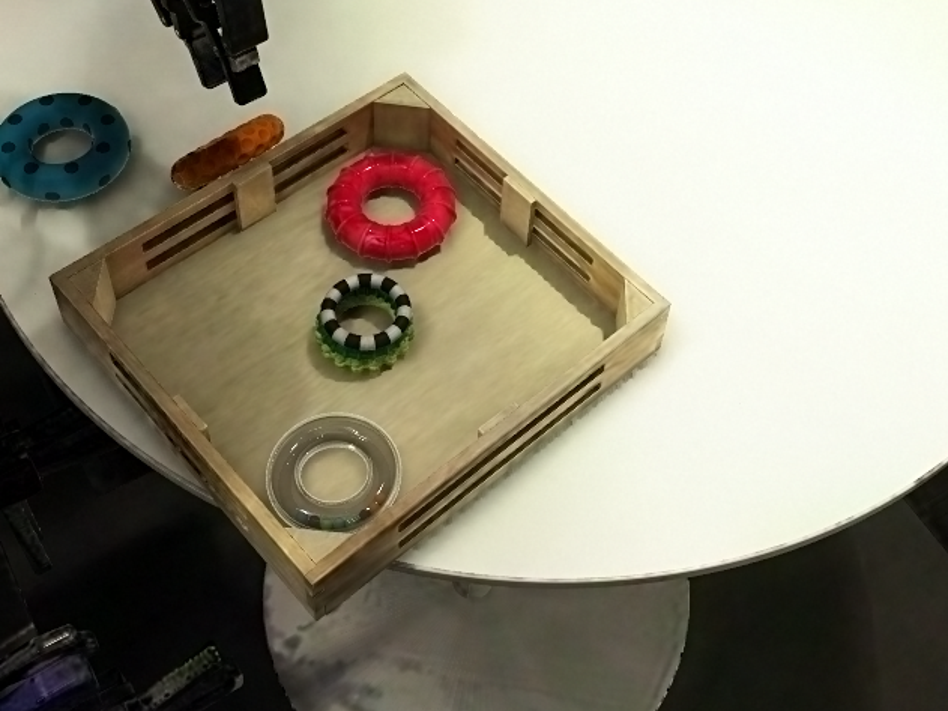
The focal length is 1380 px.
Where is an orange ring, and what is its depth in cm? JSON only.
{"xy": [272, 133], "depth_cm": 98.2}
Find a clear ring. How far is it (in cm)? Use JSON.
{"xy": [373, 436], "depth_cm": 87.7}
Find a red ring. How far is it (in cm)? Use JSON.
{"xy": [347, 223], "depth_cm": 98.1}
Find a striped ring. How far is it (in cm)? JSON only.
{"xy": [334, 292], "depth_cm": 93.0}
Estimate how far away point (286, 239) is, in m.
0.998
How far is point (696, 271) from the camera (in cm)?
101.8
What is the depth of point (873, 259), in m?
1.042
